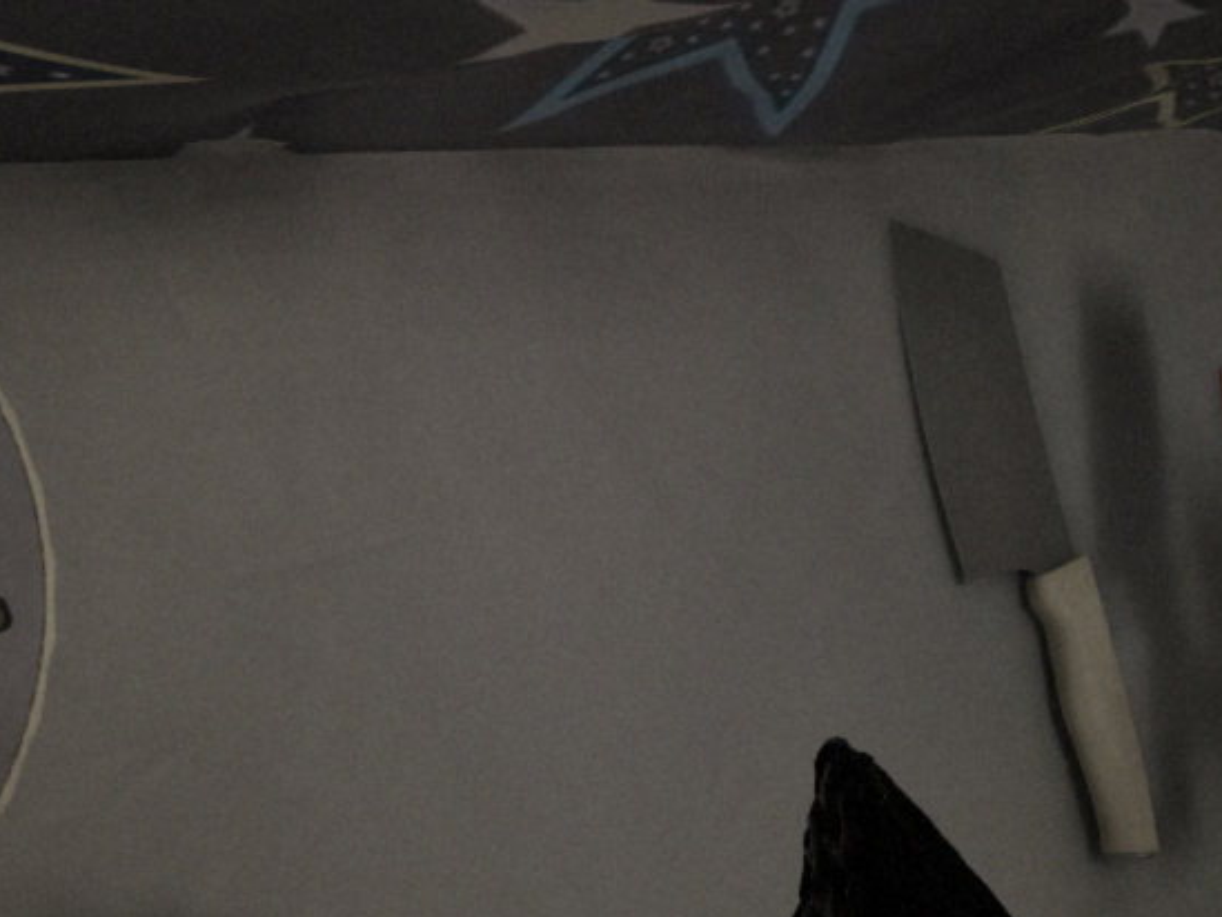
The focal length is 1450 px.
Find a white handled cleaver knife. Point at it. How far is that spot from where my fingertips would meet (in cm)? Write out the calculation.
Where the fingertips would meet: pixel (380, 798), depth ≈ 11.6 cm
White handled cleaver knife: pixel (1025, 504), depth ≈ 61.5 cm
Forward = object depth - fingertip depth = 61.5 - 11.6 = 49.9 cm
Right of the fingertips ≈ 25.9 cm
Down from the fingertips ≈ -3.4 cm
Total distance = √(forward² + right² + down²) = √(49.9² + 25.9² + (-3.4)²) = 56.3 cm
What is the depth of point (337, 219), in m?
0.50
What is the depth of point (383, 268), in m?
0.51
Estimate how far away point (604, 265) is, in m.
0.55
